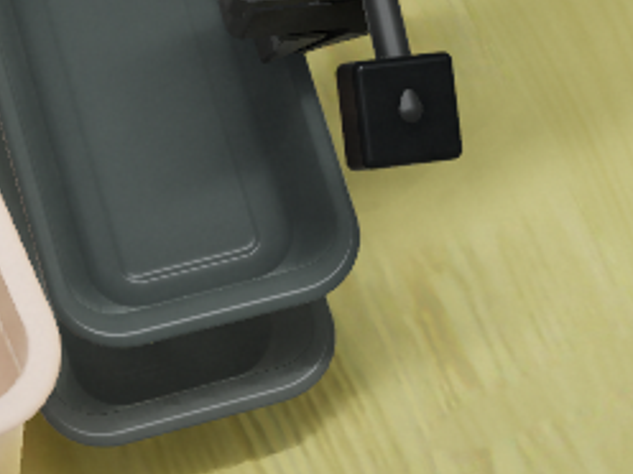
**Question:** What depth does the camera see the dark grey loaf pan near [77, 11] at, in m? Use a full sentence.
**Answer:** The dark grey loaf pan near [77, 11] sits 1.55 metres from the camera.

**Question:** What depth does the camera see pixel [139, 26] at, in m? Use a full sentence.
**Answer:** Pixel [139, 26] sits 1.55 metres from the camera.

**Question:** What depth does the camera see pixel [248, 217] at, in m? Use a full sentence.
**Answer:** Pixel [248, 217] sits 1.51 metres from the camera.

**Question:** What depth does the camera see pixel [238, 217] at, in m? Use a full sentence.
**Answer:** Pixel [238, 217] sits 1.51 metres from the camera.

